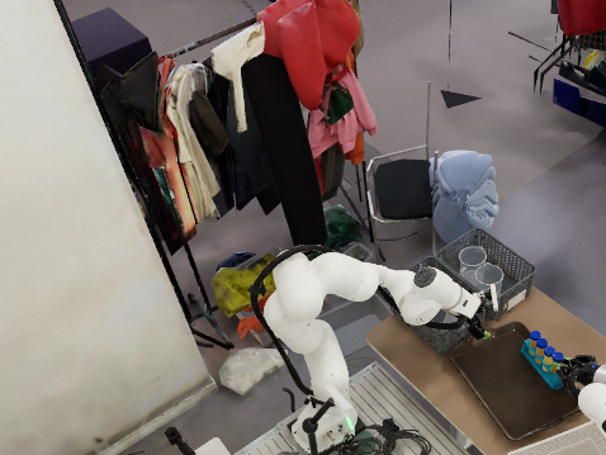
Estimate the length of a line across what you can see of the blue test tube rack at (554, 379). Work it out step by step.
Real span ≈ 18.7 cm
Opposite edges: (523, 343), (560, 387)
Span in pixels = √((560 − 523)² + (387 − 343)²) = 57 px
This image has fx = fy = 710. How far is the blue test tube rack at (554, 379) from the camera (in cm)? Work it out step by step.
Distance from the camera = focal length × real span / span in pixels = 710 × 18.7 / 57 = 232.9 cm
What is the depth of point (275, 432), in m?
2.400
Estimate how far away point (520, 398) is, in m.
2.229
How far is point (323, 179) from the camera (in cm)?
337.7
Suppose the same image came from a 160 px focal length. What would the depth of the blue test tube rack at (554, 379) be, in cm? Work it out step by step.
Distance from the camera = focal length × real span / span in pixels = 160 × 18.7 / 57 = 52.5 cm
